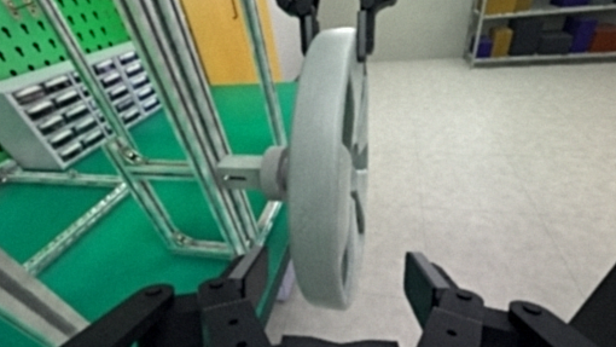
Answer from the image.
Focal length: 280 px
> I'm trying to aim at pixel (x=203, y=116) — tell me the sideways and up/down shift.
153 millimeters to the left / 90 millimeters up
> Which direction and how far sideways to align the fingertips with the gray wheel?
1 millimeter to the left
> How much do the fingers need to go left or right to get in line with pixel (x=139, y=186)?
278 millimeters to the left
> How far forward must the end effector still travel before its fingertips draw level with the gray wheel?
49 millimeters
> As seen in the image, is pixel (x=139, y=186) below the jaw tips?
no
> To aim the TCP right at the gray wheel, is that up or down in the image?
up
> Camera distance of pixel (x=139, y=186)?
407 millimeters
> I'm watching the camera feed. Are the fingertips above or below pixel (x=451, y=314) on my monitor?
above
